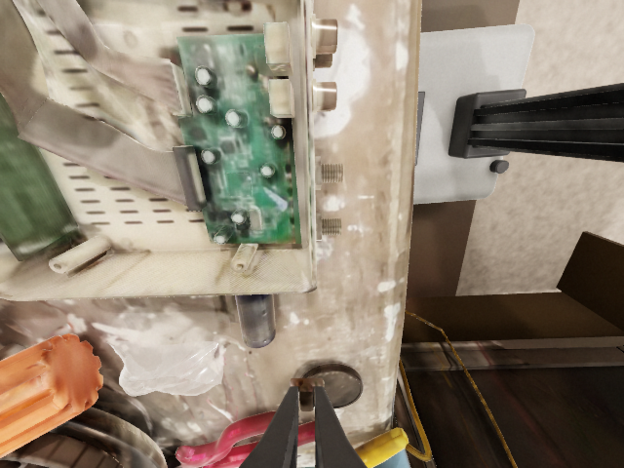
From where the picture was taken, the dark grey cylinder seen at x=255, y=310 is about 5.2 inches away.
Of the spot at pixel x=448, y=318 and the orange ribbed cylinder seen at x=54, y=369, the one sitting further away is the spot at pixel x=448, y=318.
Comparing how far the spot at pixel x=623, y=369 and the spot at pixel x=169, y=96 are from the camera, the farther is the spot at pixel x=623, y=369.
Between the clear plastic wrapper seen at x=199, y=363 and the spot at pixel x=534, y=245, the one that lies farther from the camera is the spot at pixel x=534, y=245.
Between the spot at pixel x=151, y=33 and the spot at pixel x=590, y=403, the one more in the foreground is the spot at pixel x=151, y=33.
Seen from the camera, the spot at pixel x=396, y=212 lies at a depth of 5.2 inches.
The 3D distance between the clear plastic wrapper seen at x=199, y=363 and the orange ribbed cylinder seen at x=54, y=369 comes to 3.1 inches.
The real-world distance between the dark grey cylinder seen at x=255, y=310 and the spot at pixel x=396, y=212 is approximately 4.0 inches.
